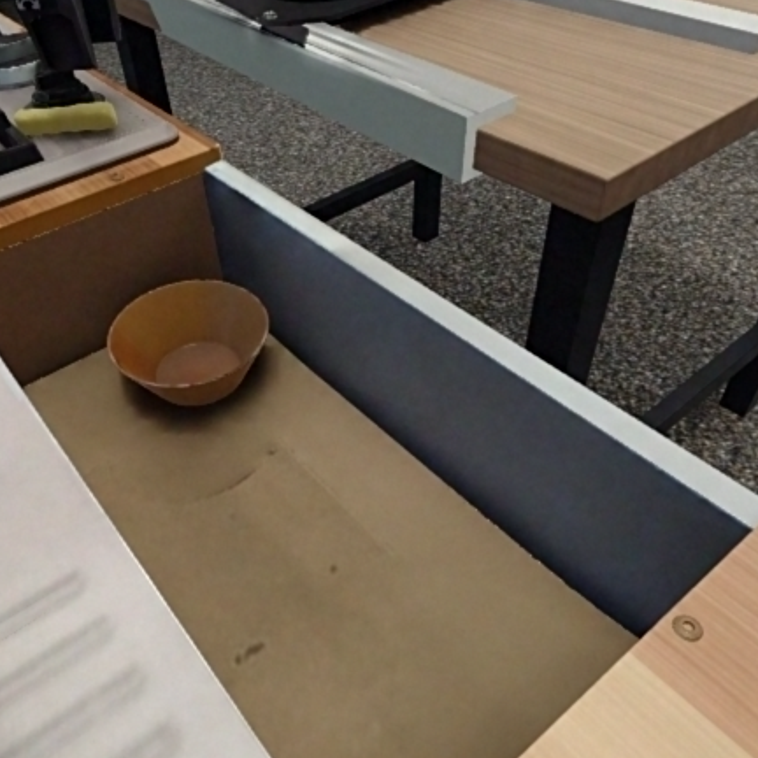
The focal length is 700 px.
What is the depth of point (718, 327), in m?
1.065
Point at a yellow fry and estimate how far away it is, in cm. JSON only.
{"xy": [100, 116], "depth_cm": 38.3}
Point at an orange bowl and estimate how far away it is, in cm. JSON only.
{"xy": [160, 350], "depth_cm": 40.3}
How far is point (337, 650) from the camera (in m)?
0.282
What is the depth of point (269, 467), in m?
0.348
